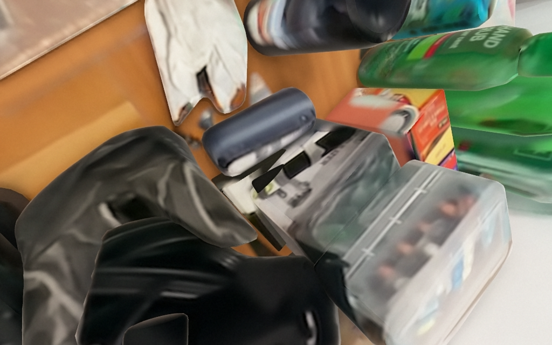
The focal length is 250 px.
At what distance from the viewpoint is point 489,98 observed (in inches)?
8.76

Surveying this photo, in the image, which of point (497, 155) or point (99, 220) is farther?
point (497, 155)

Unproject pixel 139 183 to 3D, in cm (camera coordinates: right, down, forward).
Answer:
(-8.2, 0.7, 15.1)

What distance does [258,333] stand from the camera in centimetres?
13.0

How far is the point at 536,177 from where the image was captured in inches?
8.75

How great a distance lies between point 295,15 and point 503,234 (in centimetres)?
21.3

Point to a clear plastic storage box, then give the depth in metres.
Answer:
[400, 241], 0.159 metres

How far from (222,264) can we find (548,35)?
267mm

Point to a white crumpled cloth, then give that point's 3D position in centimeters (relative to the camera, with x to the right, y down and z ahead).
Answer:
[201, 42], at (-5.5, -9.6, 18.6)

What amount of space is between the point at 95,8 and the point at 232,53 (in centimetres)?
9.1

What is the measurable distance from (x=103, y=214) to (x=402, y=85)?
27.7 cm

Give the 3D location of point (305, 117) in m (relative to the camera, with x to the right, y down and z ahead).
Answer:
(0.025, -0.047, 0.213)

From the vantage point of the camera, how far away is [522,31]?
189 mm

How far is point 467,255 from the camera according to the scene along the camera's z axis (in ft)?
0.523

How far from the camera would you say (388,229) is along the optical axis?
168 mm

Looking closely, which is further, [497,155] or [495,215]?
[497,155]

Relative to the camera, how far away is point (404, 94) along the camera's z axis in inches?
9.32

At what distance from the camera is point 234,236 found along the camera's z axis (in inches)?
6.14

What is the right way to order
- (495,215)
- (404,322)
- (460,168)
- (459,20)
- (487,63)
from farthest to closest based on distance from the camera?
(460,168)
(459,20)
(487,63)
(495,215)
(404,322)
